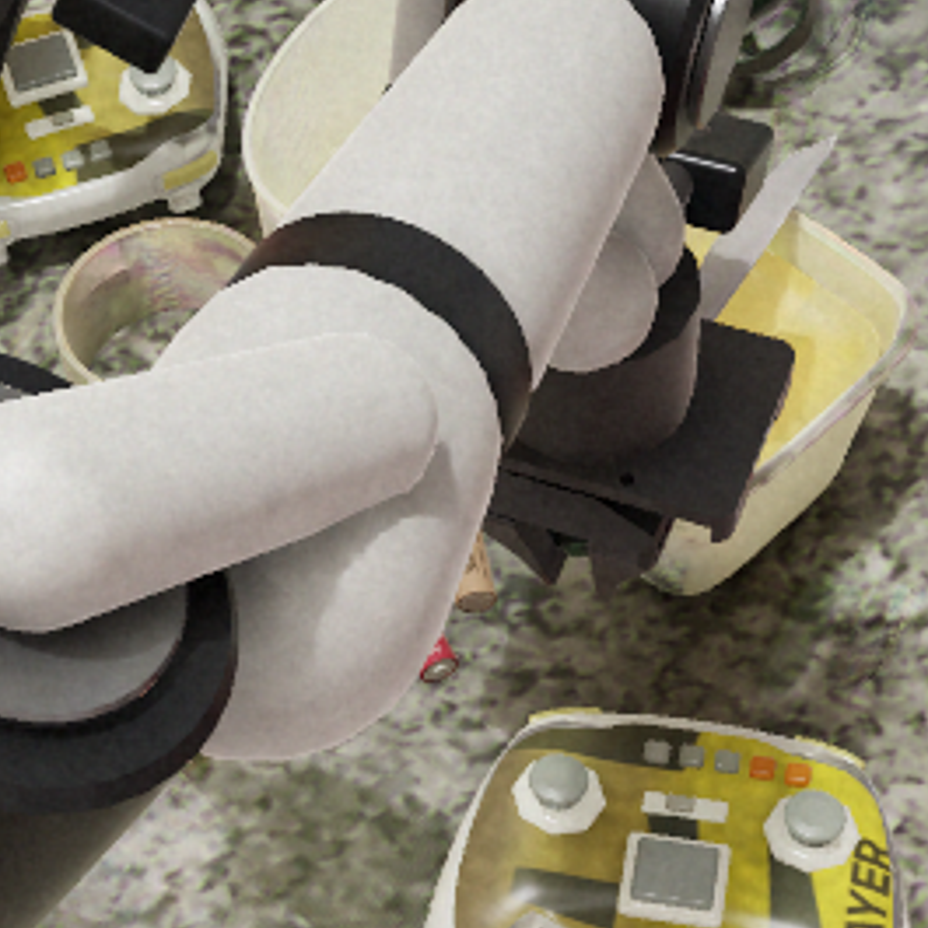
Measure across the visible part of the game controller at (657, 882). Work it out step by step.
Real size ≈ 14.0 cm
Edge pixels: (451, 849), (910, 924)
Apparent size = sqrt((910 - 451)^2 + (924 - 849)^2) = 465 px
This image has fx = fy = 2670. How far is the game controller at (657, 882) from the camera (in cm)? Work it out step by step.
Depth = focal length * real size / apparent size = 2670 * 14.0 / 465 = 80.4 cm
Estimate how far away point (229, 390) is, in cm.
42.5
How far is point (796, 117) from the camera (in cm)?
103.2
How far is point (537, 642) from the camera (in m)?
0.916
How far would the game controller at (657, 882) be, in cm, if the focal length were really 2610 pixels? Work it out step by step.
Depth = focal length * real size / apparent size = 2610 * 14.0 / 465 = 78.6 cm
